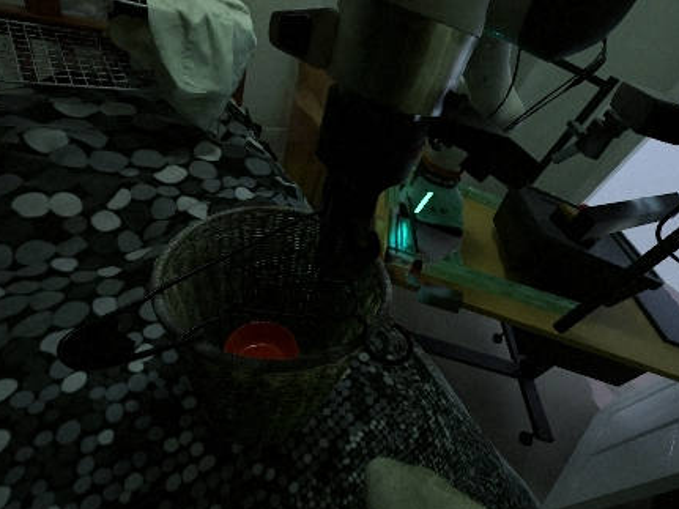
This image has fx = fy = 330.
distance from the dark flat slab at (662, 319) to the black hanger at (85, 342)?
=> ~62 in
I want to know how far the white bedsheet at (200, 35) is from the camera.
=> It's roughly 30 in from the lens.
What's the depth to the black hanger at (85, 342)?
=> Close to 11 in.
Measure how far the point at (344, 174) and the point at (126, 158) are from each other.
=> Just about 34 in.
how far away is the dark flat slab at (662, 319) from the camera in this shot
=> The depth is 44 in.
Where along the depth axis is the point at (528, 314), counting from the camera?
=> Roughly 37 in from the viewpoint.
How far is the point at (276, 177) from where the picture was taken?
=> Approximately 40 in.
